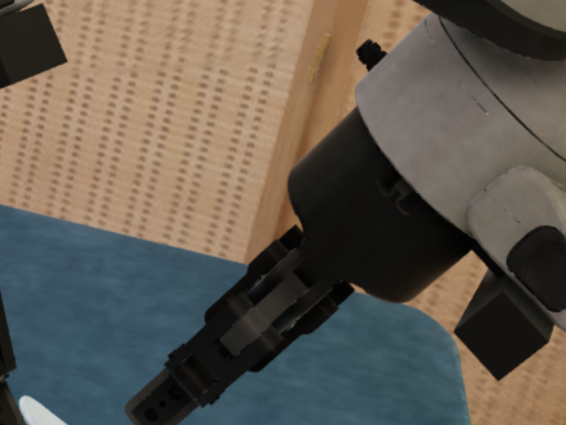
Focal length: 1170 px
depth to the point at [561, 71]: 40.9 centimetres
depth to the point at [315, 192]: 46.1 centimetres
depth to the point at [254, 196]: 135.6 centimetres
